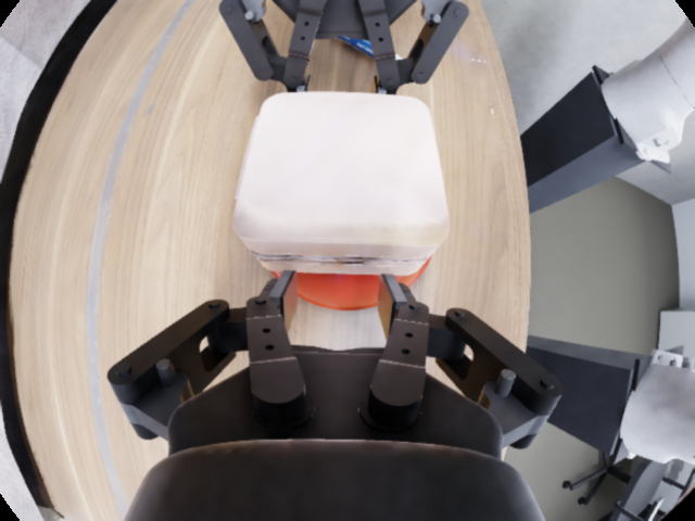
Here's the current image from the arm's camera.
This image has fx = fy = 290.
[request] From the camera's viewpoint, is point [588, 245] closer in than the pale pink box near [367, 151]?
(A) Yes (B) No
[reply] B
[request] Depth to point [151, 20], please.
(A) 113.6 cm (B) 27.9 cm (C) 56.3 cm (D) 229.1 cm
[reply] B
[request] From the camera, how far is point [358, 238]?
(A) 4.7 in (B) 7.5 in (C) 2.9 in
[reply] A
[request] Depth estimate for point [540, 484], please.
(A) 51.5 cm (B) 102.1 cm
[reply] B
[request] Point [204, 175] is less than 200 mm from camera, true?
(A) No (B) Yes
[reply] A
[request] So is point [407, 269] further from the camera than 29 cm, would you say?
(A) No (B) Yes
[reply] A
